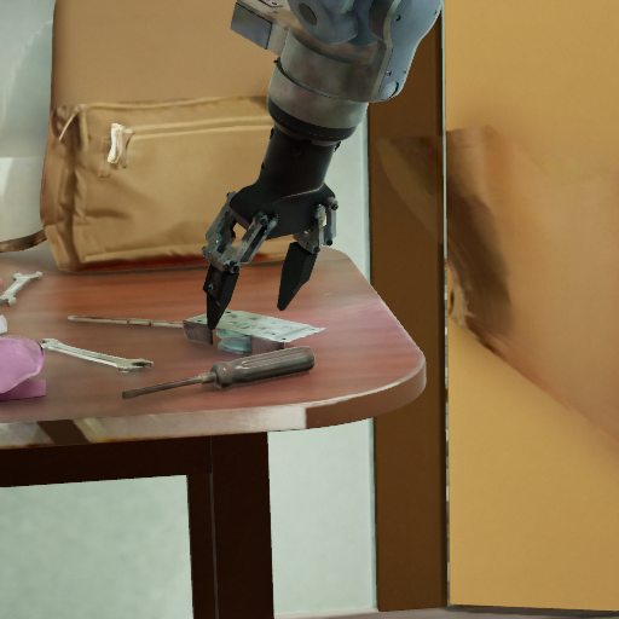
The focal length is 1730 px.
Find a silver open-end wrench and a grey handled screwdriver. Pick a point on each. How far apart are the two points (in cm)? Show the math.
Silver open-end wrench: pixel (50, 346), depth: about 138.7 cm
Grey handled screwdriver: pixel (284, 366), depth: about 128.6 cm
Difference across the image: about 19.0 cm
Depth difference = 138.7 - 128.6 = 10.1 cm
Straight-line distance = sqrt(difference across the image^2 + depth difference^2) = sqrt(19.0^2 + 10.1^2) = 21.5 cm
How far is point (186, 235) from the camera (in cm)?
165.6
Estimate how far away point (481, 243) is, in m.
1.892
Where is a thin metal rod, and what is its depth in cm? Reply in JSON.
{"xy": [102, 318], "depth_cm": 147.5}
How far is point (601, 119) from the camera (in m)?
1.839
